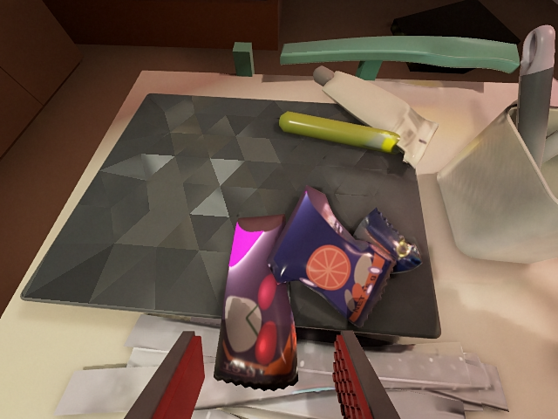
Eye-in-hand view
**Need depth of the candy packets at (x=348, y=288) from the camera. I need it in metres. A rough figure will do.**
0.12 m

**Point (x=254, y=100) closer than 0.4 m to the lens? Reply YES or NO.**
YES

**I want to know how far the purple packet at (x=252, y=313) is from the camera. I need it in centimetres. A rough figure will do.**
11 cm

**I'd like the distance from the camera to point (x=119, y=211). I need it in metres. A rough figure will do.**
0.16 m

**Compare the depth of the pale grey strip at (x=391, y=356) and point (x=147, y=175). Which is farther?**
point (x=147, y=175)

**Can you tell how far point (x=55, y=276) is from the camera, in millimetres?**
137 mm

